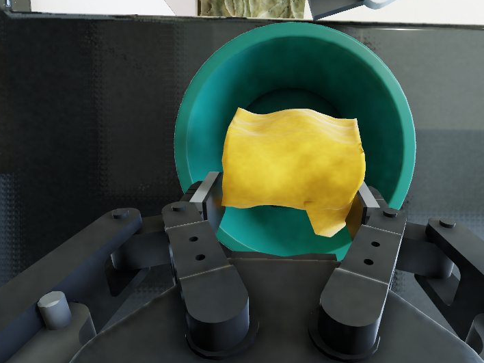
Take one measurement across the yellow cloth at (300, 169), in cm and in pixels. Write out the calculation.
Real size ≈ 5.9 cm
Opposite edges: (222, 154), (362, 181)
Size in the image = √((362 - 222)² + (181 - 154)²) = 143 px
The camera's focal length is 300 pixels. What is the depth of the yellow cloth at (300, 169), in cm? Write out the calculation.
Depth = focal length × real size / size in the image = 300 × 5.9 / 143 = 12.4 cm
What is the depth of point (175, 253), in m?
0.08
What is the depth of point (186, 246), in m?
0.08
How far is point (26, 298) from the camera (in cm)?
6.8
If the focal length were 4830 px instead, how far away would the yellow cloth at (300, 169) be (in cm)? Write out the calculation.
Depth = focal length × real size / size in the image = 4830 × 5.9 / 143 = 199.3 cm
